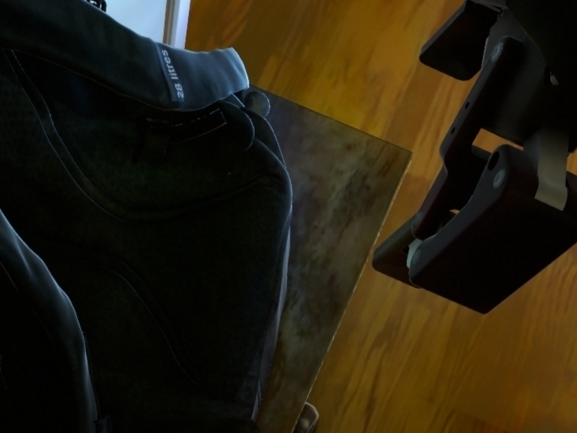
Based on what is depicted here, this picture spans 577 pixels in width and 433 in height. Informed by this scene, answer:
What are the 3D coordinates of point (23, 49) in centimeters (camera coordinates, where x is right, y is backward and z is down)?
(-18.3, -83.7, -11.5)

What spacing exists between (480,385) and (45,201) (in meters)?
1.154

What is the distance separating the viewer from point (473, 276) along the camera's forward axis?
35.3 centimetres

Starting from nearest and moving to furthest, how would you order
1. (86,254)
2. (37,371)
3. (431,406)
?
(37,371)
(86,254)
(431,406)

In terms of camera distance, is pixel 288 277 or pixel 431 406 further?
pixel 431 406

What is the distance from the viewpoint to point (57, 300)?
831 mm

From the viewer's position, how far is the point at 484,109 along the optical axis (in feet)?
1.183

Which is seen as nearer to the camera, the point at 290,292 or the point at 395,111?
the point at 290,292

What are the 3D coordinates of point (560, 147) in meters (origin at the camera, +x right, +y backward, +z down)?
(0.076, -0.337, -0.019)

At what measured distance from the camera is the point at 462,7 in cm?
43.5

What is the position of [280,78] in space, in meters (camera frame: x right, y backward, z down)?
(-0.014, -2.202, -0.251)

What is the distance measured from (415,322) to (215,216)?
101.5cm

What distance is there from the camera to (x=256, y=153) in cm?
102.0

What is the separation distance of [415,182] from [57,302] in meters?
1.349

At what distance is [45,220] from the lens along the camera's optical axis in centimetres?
91.2

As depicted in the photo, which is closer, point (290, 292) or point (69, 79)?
point (69, 79)

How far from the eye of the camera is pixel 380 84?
222.8 centimetres

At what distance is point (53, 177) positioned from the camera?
909 millimetres

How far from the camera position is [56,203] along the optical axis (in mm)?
916

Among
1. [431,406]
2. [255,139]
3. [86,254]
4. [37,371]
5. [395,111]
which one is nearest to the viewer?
[37,371]

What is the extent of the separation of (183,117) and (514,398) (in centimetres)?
109.5

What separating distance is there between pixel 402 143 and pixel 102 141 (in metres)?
1.265

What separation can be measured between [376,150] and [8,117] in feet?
1.383
